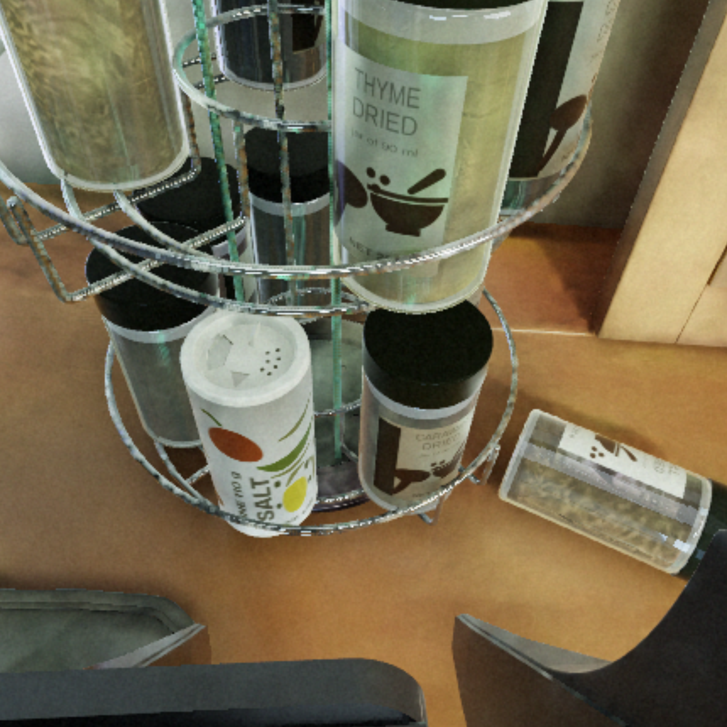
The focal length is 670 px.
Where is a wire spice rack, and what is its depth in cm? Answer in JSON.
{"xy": [333, 477], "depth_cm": 29.9}
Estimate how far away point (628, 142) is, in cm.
39.3
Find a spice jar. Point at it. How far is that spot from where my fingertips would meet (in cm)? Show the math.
Where the fingertips would meet: pixel (333, 635), depth: about 15.5 cm
Spice jar: pixel (426, 460), depth: about 24.5 cm
Ahead = object depth - fingertip depth = 24.5 - 15.5 = 9.0 cm
Right of the fingertips: about 2.6 cm
Down from the fingertips: about -2.6 cm
Straight-line distance = sqrt(ahead^2 + right^2 + down^2) = sqrt(9.0^2 + 2.6^2 + (-2.6)^2) = 9.7 cm
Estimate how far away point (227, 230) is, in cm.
19.9
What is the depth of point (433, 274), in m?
0.163
